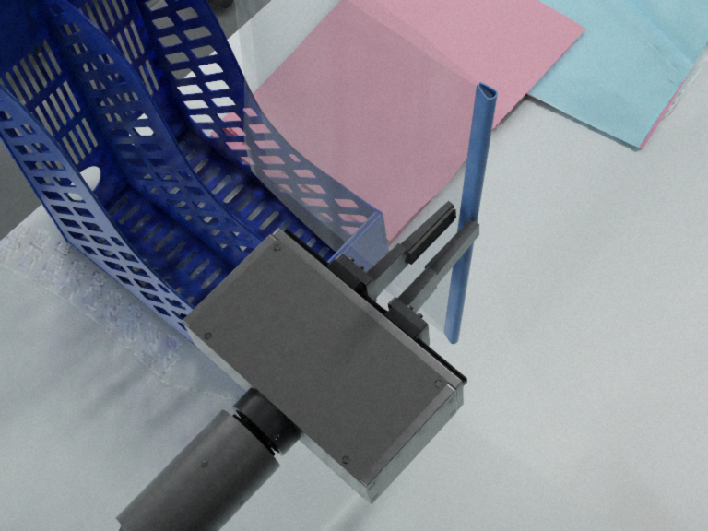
The depth of the blue plastic slide bar at (485, 128) is 70.8 cm.
The distance from the camera to the blue document holder at (66, 215) is 109.3 cm.
The distance separating the blue document holder at (66, 215) and the blue plastic slide bar at (485, 128) is roughly 50.0 cm.
A straight line from the spot at pixel (151, 253) to the spot at pixel (504, 74) would be 37.8 cm long.
